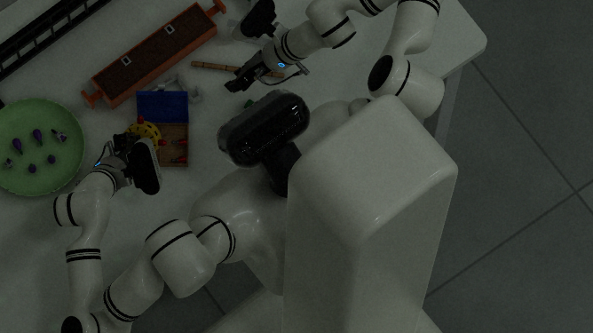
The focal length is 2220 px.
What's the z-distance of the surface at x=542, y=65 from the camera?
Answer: 5.04 m.
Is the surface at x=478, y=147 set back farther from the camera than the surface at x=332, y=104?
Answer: Yep.
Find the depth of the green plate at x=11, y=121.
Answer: 4.19 m.
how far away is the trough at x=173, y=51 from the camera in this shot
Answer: 4.21 m.
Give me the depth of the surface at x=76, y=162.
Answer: 4.16 m.
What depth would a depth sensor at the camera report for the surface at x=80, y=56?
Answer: 4.24 m.
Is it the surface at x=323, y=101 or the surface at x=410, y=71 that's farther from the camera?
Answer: The surface at x=323, y=101.
